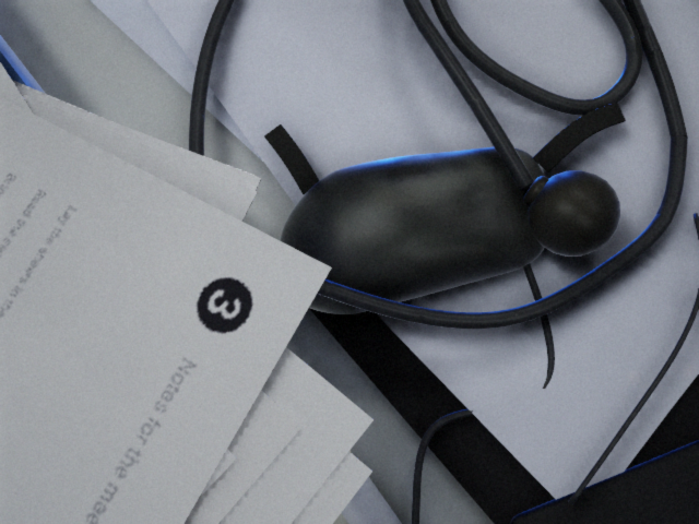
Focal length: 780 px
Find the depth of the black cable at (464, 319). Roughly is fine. about 31 centimetres
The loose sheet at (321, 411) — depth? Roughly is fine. about 22 centimetres
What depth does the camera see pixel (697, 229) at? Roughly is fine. about 31 centimetres
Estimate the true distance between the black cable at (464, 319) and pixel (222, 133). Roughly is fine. about 14 centimetres
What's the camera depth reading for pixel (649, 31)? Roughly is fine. about 33 centimetres
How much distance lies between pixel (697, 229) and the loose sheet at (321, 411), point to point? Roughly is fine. about 18 centimetres
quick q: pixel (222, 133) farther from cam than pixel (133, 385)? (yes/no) yes
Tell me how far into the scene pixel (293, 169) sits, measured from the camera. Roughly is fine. about 33 centimetres
